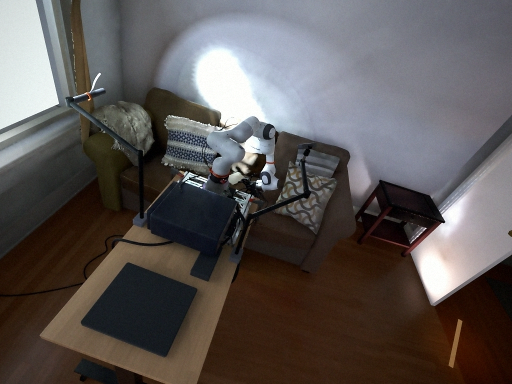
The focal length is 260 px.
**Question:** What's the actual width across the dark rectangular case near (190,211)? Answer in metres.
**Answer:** 0.40 m

